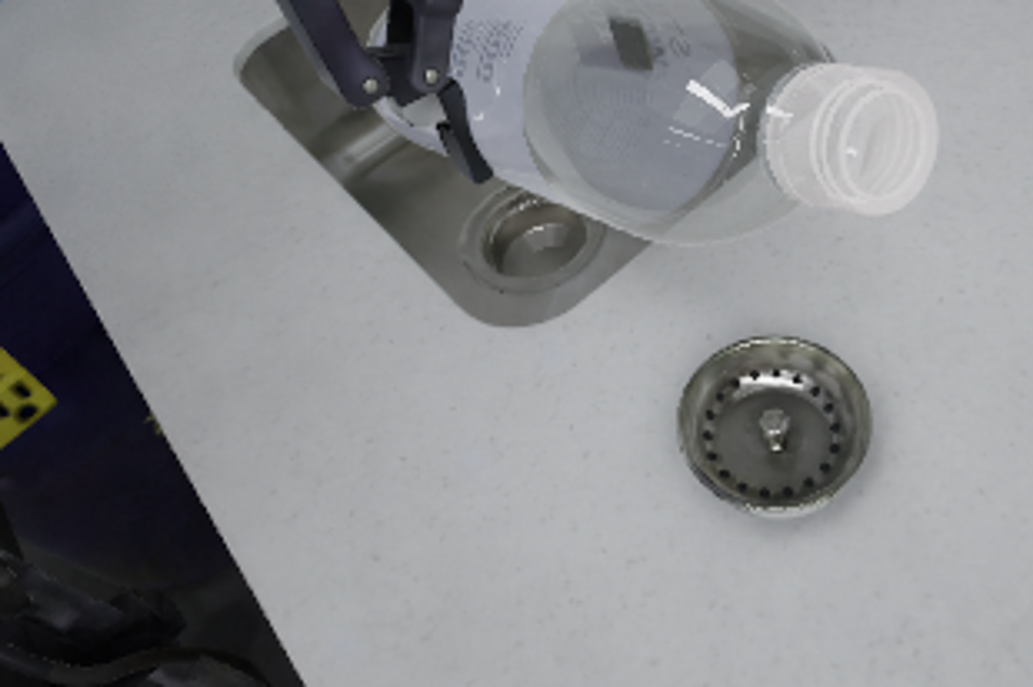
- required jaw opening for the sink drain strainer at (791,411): 80 millimetres
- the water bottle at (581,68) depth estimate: 230 millimetres
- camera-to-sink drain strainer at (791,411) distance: 408 millimetres
